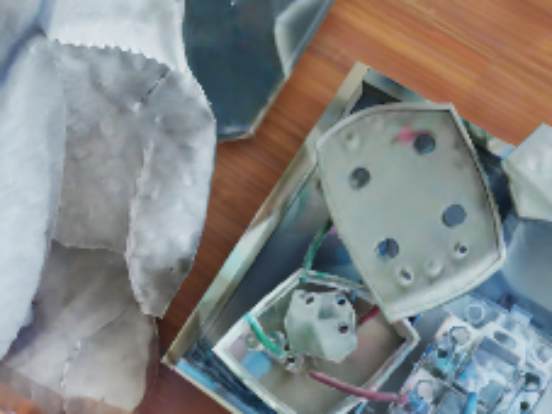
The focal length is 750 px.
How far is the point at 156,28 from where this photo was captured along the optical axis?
1.092ft

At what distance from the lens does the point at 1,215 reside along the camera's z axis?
32.5 centimetres

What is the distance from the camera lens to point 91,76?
344mm

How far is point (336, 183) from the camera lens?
304mm

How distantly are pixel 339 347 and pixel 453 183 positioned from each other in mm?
79

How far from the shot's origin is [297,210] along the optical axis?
351mm

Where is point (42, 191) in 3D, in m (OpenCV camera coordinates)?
(-0.103, -0.007, 0.326)

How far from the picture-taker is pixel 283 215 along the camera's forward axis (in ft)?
1.155

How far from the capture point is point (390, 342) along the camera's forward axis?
324 millimetres

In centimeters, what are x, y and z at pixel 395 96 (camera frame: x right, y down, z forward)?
(5.3, -5.0, 34.6)

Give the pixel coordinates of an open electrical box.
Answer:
(290, 332)

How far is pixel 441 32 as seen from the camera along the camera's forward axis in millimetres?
408
